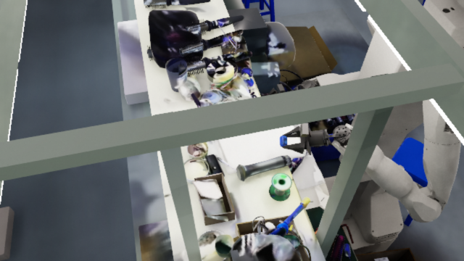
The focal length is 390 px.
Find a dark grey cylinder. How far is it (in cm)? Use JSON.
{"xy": [251, 170], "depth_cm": 144.7}
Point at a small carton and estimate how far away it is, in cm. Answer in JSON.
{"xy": [217, 197], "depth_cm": 136.8}
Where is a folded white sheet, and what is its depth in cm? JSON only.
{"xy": [309, 172], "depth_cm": 202.9}
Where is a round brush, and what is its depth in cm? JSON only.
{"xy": [206, 25], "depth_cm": 197.1}
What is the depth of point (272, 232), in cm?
123.4
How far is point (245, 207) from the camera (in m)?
1.409
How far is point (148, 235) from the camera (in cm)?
180.9
